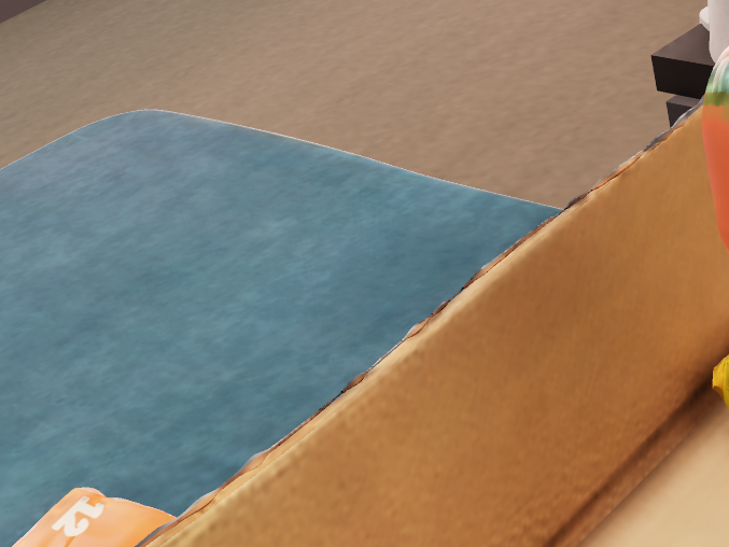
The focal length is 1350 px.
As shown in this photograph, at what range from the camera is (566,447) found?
0.487m

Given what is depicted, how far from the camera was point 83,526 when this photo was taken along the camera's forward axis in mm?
506

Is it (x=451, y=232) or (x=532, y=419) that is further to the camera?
(x=451, y=232)

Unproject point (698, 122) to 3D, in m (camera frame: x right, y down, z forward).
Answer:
(0.127, -0.057, 0.511)

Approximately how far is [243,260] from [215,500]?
1.268 feet

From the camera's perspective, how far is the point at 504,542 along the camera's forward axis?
472 millimetres

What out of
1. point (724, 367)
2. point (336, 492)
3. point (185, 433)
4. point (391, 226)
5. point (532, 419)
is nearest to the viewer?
point (336, 492)

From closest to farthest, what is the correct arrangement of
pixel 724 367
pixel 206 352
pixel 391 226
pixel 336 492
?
1. pixel 336 492
2. pixel 724 367
3. pixel 206 352
4. pixel 391 226

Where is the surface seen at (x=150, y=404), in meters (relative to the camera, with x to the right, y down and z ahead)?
(-0.105, 0.064, 0.665)

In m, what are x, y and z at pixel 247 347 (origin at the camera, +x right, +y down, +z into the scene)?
(-0.059, 0.037, 0.686)

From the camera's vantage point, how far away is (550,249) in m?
0.465

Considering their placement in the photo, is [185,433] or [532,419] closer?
[532,419]

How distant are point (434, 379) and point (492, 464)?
0.045 m

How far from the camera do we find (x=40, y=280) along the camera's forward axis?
814mm

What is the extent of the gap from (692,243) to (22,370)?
377 mm

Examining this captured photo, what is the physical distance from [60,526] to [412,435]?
154 mm

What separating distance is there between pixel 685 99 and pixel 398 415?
437mm

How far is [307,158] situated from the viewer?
86.3 cm

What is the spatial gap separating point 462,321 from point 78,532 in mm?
170

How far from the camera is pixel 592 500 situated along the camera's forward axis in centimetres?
50.1

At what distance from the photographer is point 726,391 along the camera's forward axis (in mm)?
510

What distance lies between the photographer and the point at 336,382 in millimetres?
638

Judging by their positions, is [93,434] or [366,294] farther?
[366,294]
